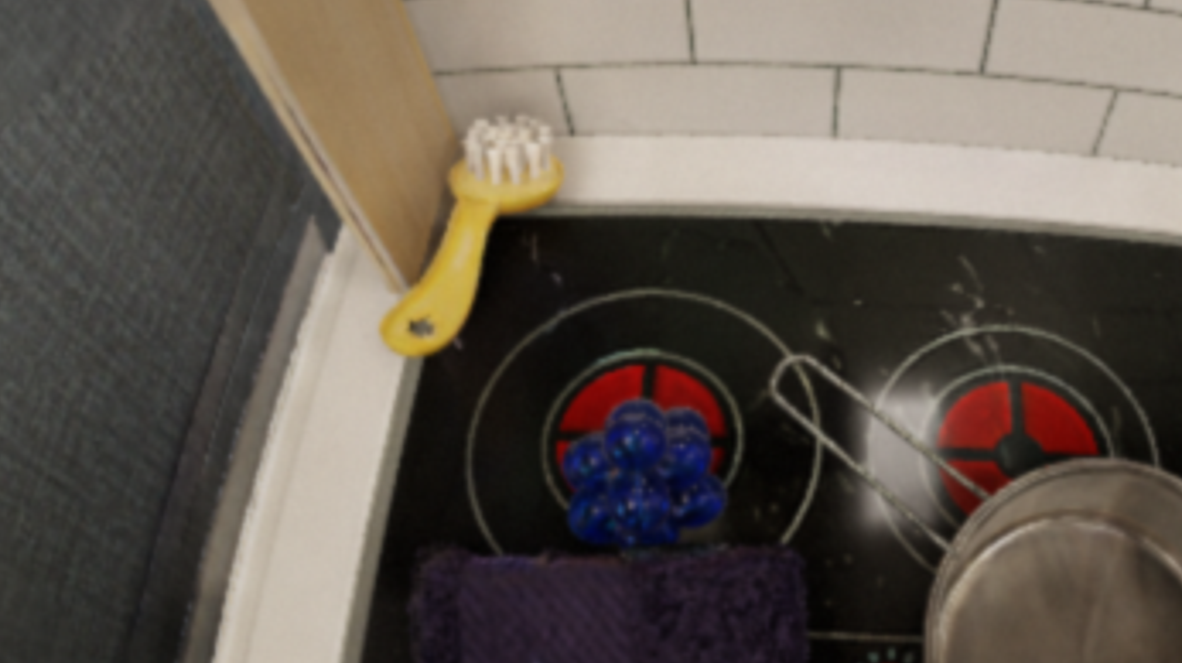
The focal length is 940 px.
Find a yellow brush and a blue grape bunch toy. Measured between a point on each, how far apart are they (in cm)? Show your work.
Yellow brush: at (493, 189), depth ≈ 30.6 cm
Blue grape bunch toy: at (643, 493), depth ≈ 24.6 cm
Difference in the image plane ≈ 11.7 cm
Depth difference = 30.6 - 24.6 = 6.0 cm
Distance = √(difference in the image plane² + depth difference²) = √(11.7² + 6.0²) = 13.1 cm
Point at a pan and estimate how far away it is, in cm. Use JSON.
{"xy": [1132, 596], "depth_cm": 24.9}
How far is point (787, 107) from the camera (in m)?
0.318
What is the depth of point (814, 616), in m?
0.256
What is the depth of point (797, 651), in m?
0.236
